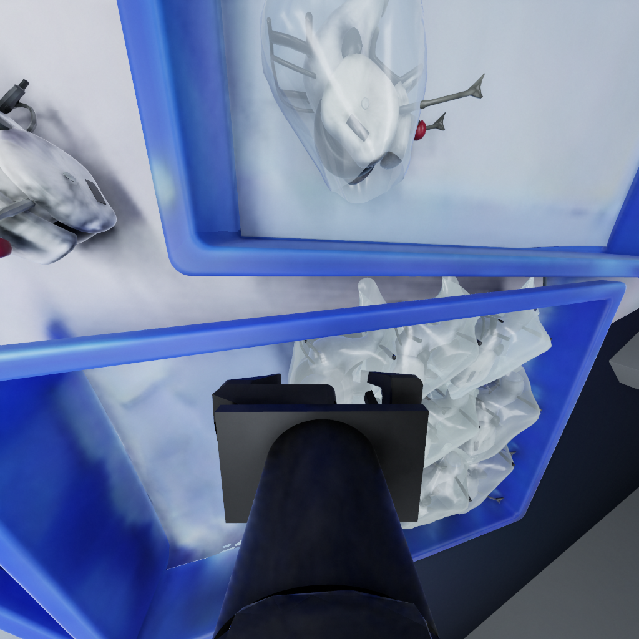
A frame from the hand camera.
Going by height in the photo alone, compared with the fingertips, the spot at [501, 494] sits lower.
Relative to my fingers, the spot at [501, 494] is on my right.
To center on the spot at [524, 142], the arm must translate right.
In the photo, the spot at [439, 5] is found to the right of the gripper.
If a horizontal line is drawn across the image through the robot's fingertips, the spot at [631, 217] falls above it.
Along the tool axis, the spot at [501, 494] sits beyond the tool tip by 9.1 cm.
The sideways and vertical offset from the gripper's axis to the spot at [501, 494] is 30.1 cm right and 25.0 cm down.
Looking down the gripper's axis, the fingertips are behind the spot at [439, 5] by 1.6 cm.
